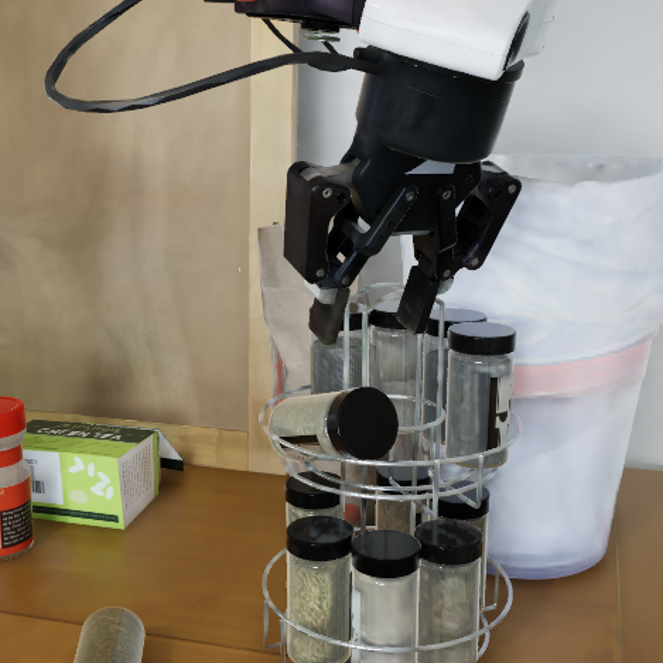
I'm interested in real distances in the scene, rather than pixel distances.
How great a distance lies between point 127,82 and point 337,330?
52.1cm

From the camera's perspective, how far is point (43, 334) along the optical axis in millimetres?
1020

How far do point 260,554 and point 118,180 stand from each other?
0.407 metres

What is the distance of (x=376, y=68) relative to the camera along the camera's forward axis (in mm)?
455

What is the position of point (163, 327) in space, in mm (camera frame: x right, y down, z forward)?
(-174, -4, 984)

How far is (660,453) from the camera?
1033 millimetres

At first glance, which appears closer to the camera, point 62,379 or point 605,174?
point 605,174

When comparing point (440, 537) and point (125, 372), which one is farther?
point (125, 372)

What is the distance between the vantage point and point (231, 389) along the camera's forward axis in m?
0.979

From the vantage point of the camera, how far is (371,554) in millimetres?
597

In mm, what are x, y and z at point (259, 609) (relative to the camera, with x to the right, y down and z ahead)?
(-56, 214, 735)

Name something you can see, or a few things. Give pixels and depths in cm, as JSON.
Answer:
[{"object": "green box", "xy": [84, 488], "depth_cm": 86.0}, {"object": "wire spice rack", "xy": [364, 488], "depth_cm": 60.8}, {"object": "spice jar", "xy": [386, 595], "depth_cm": 59.6}]

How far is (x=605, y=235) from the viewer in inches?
26.53

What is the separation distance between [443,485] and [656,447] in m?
0.504

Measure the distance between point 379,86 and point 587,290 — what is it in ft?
0.943

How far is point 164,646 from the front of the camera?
2.252ft

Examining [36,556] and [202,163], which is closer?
[36,556]

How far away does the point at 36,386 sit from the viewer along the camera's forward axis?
1.034m
